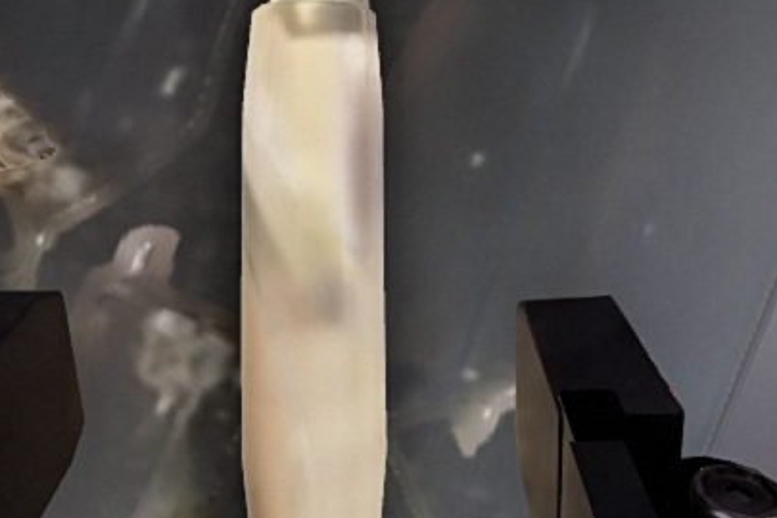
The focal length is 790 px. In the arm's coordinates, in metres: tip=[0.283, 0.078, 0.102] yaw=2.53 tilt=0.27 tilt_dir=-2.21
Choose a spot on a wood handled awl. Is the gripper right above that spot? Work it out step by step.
Wood handled awl: pixel (334, 440)
Where the gripper would land: (320, 303)
Gap right in the picture ≈ 0.002 m
Gap up in the picture ≈ -0.018 m
Picture right, in the arm's axes = (cos(yaw), sin(yaw)) = (cos(2.53), sin(2.53)) = (-0.819, 0.574)
Picture up, in the arm's axes = (-sin(yaw), cos(yaw)) = (-0.574, -0.819)
Move = gap right · picture right + gap up · picture up = 0.002 · (-0.819, 0.574) + (-0.018) · (-0.574, -0.819) = (0.009, 0.016) m
Target = tip + move = (0.283, 0.078) + (0.009, 0.016) = (0.292, 0.094) m
Length of the move = √(0.009² + 0.016²) = 0.018 m
Lined up (within 0.02 m)? 0.018 < 0.02, so yes
